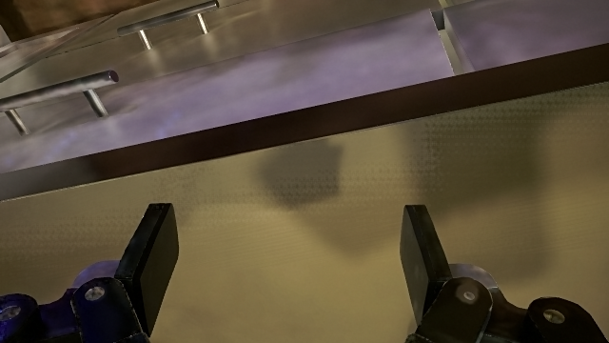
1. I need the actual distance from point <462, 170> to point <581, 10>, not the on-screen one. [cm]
16.1 centimeters
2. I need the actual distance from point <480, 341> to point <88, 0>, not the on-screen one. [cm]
124.9 centimeters
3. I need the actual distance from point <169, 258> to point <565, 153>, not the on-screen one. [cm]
17.3 centimeters
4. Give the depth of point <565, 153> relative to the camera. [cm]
21.0 centimeters
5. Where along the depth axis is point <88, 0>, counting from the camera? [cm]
113.3 centimeters
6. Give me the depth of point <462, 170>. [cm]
22.1 centimeters
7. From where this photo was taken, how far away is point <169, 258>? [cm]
15.0 centimeters
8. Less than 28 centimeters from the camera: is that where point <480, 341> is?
yes
